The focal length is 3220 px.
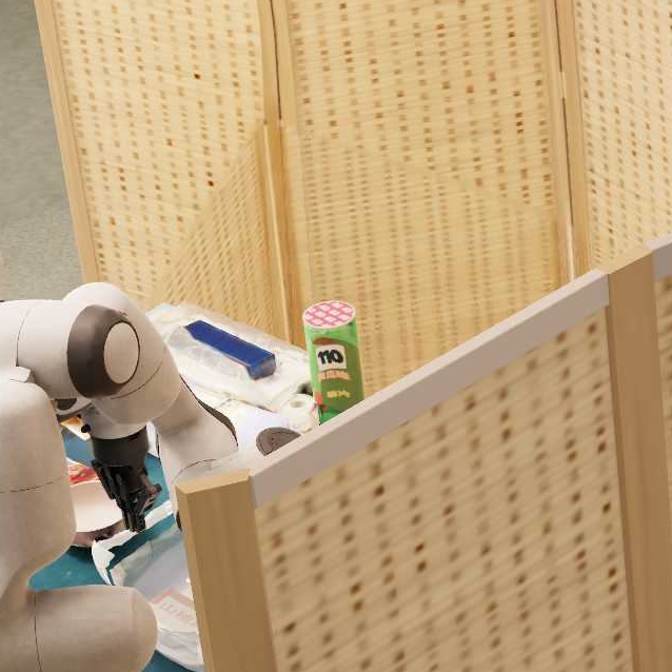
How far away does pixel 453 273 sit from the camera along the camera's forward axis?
5.202 m

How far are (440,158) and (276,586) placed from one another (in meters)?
2.459

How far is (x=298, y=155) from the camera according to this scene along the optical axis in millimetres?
5029

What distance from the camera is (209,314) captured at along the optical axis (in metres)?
4.782

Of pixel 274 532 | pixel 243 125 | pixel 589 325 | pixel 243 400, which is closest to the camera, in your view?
pixel 274 532

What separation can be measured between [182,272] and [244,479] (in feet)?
8.828

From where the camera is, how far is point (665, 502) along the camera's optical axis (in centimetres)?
299.7

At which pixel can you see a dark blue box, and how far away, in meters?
(248, 354), 4.611 meters

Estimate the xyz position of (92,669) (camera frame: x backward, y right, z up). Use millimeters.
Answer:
(-3578, -271, -370)

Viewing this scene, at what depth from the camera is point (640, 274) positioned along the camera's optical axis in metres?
2.864

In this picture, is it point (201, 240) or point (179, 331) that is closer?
point (179, 331)

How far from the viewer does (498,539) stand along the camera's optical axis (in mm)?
2867

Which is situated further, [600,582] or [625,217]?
[625,217]

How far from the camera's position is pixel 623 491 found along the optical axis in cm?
295.9

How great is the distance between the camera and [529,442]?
285.2 centimetres

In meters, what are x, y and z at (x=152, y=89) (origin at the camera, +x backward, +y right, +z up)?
(-5.137, -0.293, 0.393)

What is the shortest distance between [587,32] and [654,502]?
207.3 centimetres

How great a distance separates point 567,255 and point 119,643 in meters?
1.814
